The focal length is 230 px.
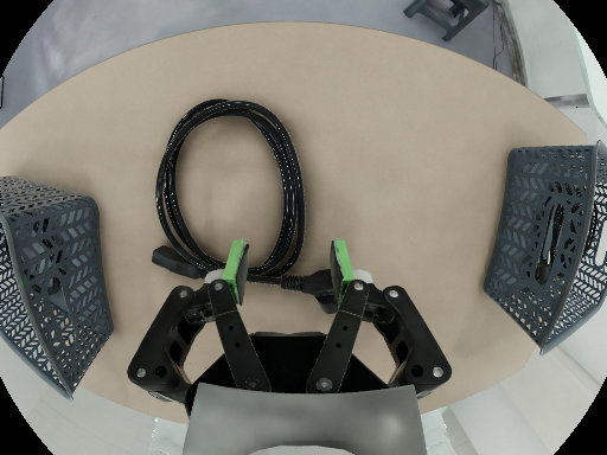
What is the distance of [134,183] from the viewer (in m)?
0.189

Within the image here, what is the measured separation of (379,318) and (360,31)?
0.797ft

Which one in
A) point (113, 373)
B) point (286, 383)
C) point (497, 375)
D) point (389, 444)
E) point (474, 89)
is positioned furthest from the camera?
point (497, 375)

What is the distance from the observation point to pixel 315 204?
0.206m

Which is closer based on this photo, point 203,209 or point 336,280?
point 336,280

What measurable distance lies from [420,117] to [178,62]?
0.789 ft

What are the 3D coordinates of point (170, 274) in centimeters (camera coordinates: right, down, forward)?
(-14.1, 5.0, 21.6)

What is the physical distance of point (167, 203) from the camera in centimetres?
19.1

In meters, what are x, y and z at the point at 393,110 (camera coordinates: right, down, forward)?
(0.083, -0.108, 0.186)

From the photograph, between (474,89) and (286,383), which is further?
(474,89)

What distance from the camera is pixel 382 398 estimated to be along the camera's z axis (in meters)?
0.038

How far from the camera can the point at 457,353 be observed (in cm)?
27.9

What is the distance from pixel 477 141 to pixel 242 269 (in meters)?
0.266

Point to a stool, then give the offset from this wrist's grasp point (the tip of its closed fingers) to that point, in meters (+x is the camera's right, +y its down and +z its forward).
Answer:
(410, 8), offset (0.602, -1.222, 0.618)

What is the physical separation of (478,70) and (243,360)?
0.340 m

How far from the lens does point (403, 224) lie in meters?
0.215

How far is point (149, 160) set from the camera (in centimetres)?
18.5

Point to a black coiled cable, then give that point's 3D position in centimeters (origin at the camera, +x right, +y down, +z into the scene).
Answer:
(288, 159), at (-1.2, -5.5, 18.1)

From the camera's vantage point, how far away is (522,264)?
177 millimetres

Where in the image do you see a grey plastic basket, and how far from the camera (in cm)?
(88,279), 17.9 cm
